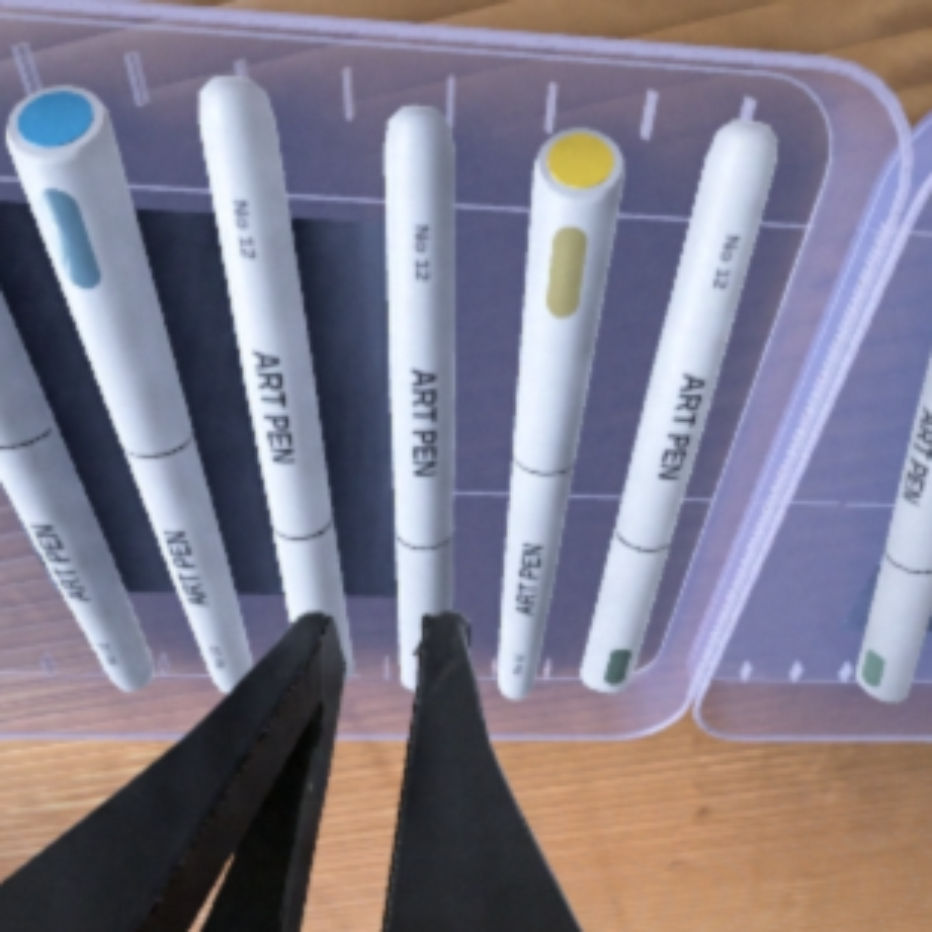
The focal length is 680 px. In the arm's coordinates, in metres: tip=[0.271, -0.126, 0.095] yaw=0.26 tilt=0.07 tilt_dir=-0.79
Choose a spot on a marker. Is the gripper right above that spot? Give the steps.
Marker: pixel (241, 174)
Going straight down, the gripper lands at: (401, 518)
Gap right in the picture ≈ -0.015 m
Gap up in the picture ≈ 0.064 m
Picture right, in the arm's axes = (cos(yaw), sin(yaw)) = (cos(0.26), sin(0.26)) = (0.966, 0.257)
Picture up, in the arm's axes = (-sin(yaw), cos(yaw)) = (-0.257, 0.966)
Move = gap right × picture right + gap up × picture up = -0.015 × (0.966, 0.257) + 0.064 × (-0.257, 0.966) = (-0.031, 0.058) m
Goal = tip + move = (0.271, -0.126) + (-0.031, 0.058) = (0.240, -0.068) m
Length of the move = √((-0.031)² + 0.058²) = 0.066 m
Lined up (within 0.02 m)? 0.066 ≥ 0.02, so no
